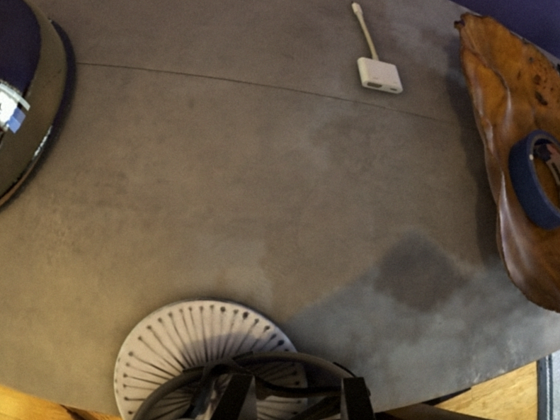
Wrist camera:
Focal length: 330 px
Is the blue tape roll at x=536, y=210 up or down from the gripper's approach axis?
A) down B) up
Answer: B
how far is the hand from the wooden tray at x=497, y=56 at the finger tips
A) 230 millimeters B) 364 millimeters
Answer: B
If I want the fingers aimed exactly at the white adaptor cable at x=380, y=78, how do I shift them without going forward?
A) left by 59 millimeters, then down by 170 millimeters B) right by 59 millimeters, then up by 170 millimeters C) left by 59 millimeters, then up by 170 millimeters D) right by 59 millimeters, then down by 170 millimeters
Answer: B
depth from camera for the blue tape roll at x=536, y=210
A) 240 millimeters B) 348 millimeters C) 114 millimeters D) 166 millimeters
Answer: A
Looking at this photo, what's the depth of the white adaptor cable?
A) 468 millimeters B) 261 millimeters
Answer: B
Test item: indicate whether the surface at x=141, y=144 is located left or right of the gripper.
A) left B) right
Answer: A
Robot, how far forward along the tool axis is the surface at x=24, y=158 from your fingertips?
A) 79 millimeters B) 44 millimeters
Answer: B
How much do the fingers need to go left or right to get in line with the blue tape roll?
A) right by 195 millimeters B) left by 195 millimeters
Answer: A
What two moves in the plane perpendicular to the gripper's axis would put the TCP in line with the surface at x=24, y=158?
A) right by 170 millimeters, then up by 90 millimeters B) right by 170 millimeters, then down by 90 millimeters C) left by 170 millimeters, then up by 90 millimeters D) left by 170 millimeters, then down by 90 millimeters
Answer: C
